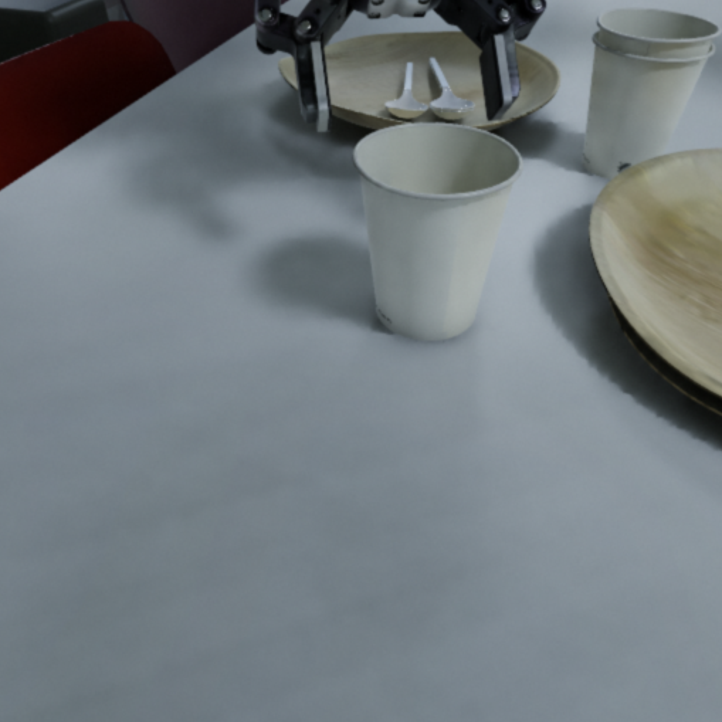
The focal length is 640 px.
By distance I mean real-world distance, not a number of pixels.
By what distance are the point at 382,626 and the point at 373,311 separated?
176mm

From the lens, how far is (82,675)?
212 millimetres

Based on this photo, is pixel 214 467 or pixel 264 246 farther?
pixel 264 246

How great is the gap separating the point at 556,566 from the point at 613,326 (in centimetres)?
15.3

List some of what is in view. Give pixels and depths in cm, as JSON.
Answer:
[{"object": "white cup", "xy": [409, 203], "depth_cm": 27.2}, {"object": "white plastic spoon", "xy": [409, 105], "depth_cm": 55.7}]

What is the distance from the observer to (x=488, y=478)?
0.268m

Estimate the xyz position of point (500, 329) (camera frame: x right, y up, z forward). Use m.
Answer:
(0.074, 0.017, 0.340)

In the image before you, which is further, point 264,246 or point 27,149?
point 27,149

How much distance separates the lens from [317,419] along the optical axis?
294 millimetres

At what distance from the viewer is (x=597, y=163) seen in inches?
18.29

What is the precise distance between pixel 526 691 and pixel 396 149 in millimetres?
246

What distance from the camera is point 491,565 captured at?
238mm

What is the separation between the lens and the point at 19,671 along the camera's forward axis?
0.213 metres

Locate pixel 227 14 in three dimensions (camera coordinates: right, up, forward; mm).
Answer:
(-224, 582, 1067)

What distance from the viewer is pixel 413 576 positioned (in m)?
0.236

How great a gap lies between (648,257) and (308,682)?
0.286 metres

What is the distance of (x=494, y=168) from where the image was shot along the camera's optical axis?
1.030 feet

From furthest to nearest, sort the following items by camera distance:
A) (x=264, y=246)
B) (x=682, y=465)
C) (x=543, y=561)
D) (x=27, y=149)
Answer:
(x=27, y=149), (x=264, y=246), (x=682, y=465), (x=543, y=561)
